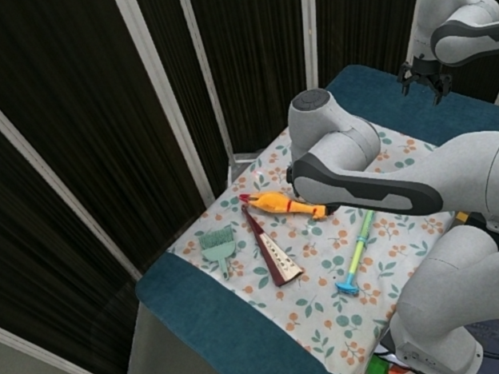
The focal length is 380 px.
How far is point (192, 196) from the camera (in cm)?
185.3
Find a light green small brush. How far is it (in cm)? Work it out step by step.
Position in the image: (217, 250)
Endpoints: (206, 258), (234, 251)
Size in the image = sqrt((234 - 206)^2 + (258 - 251)^2) = 29 px
Real size: about 9.5 cm
Depth = focal length * real size / size in the image = 380 * 9.5 / 29 = 124.5 cm
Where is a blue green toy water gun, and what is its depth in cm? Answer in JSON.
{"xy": [361, 235], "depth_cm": 120.8}
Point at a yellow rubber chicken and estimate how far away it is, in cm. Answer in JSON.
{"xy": [282, 204], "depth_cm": 130.1}
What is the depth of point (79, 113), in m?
1.276
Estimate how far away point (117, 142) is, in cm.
142.7
